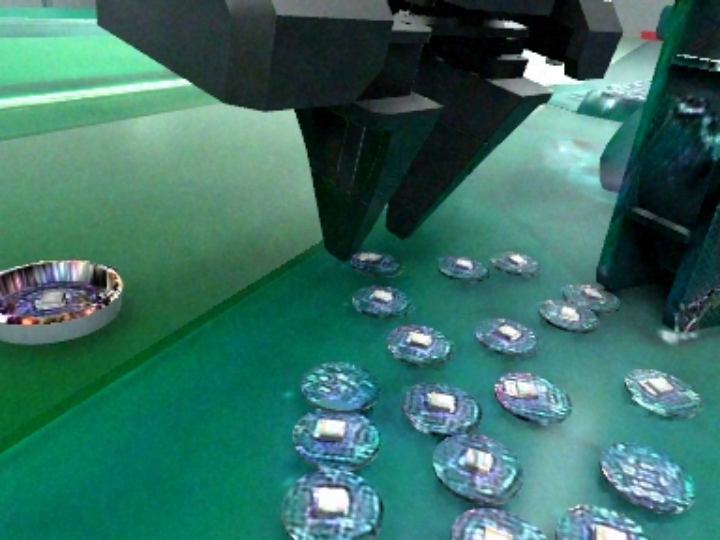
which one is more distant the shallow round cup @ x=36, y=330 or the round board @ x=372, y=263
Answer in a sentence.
Ranking the shallow round cup @ x=36, y=330 and the round board @ x=372, y=263 by depth, the farther comes out as the round board.

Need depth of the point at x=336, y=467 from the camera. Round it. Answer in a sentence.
The point at x=336, y=467 appears at a camera distance of 13 centimeters.

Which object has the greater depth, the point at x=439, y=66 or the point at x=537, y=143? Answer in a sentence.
Ranking the point at x=439, y=66 and the point at x=537, y=143 by depth, the farther comes out as the point at x=537, y=143.

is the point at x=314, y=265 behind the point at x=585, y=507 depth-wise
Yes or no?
yes

